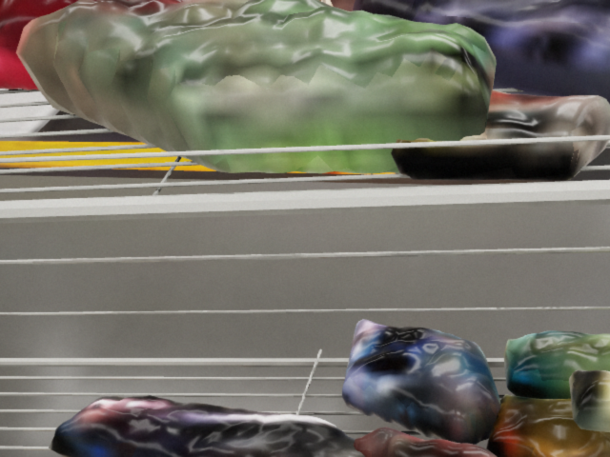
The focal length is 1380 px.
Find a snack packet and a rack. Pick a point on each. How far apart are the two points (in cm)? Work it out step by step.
Snack packet: pixel (428, 376), depth ≈ 84.6 cm
Rack: pixel (515, 191), depth ≈ 58.8 cm
Gap in the image plane ≈ 10.9 cm
Depth gap = 84.6 - 58.8 = 25.8 cm
Straight-line distance = sqrt(gap in the image plane^2 + depth gap^2) = sqrt(10.9^2 + 25.8^2) = 28.0 cm
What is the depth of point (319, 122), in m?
0.614
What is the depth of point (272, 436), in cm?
81.4
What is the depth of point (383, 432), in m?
0.789
